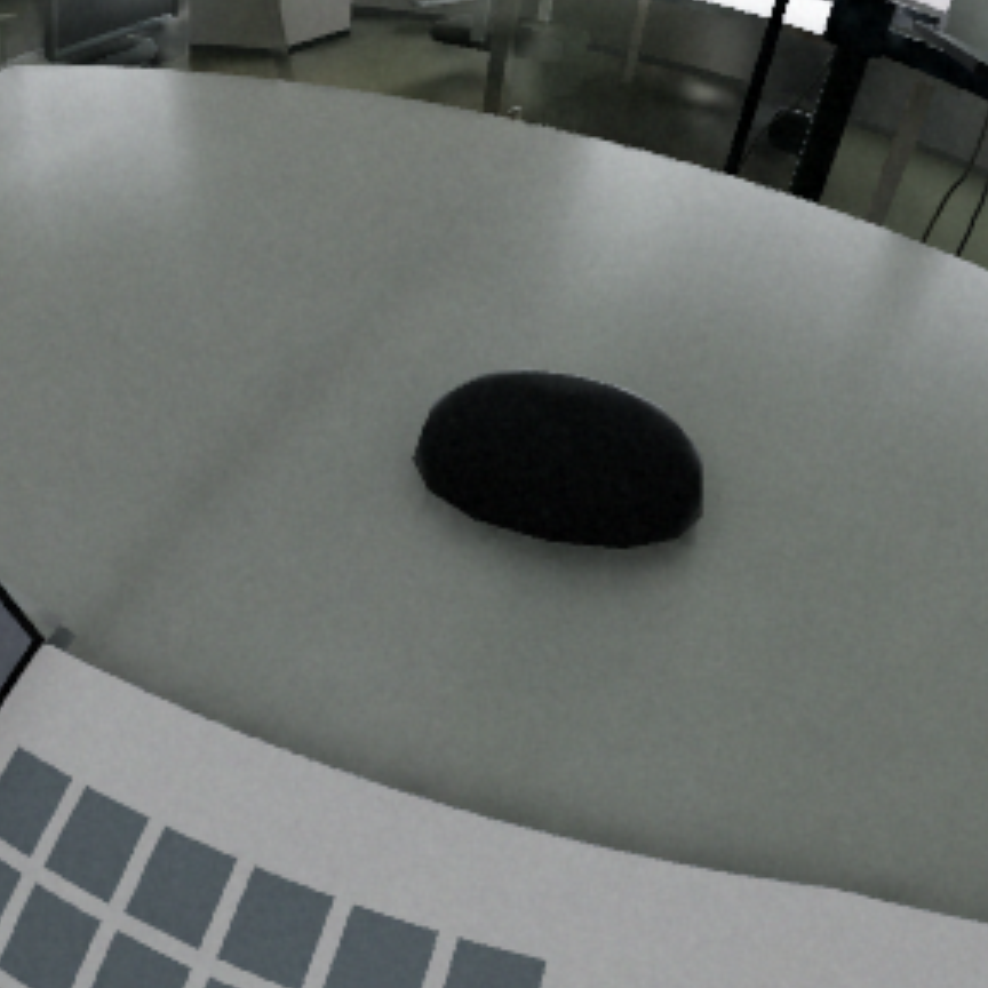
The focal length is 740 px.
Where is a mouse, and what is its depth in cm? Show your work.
Pixel: (612, 451)
Endpoints: (425, 423), (702, 492)
Apparent size = sqrt((702 - 425)^2 + (492 - 423)^2) = 285 px
Physical size: about 8.4 cm
Distance = focal length * physical size / apparent size = 740 * 8.4 / 285 = 21.8 cm
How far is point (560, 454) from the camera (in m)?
0.203
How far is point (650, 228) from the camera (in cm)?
38.9
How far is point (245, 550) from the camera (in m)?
0.191
